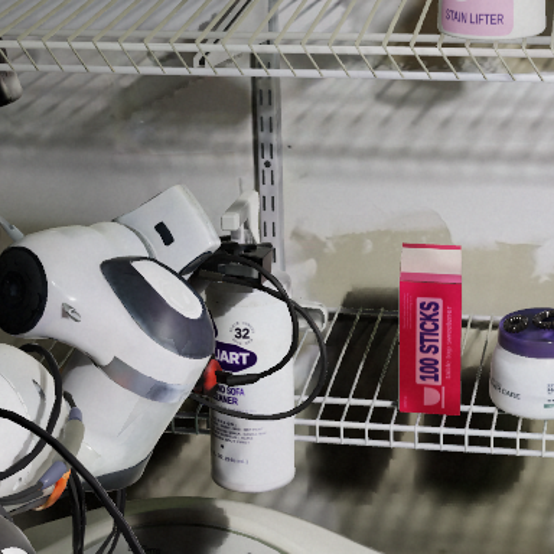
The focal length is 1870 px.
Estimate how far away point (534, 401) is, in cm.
185.5
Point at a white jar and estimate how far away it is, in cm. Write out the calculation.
Position in the image: (527, 380)
Endpoints: (526, 418), (536, 359)
Span in the image = sqrt((536 - 526)**2 + (418 - 359)**2) = 60 px
Actual span ~ 6.2 cm
Distance = focal length * actual span / span in the image = 1870 * 6.2 / 60 = 193.2 cm
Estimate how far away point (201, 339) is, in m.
1.44
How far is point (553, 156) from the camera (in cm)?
207.5
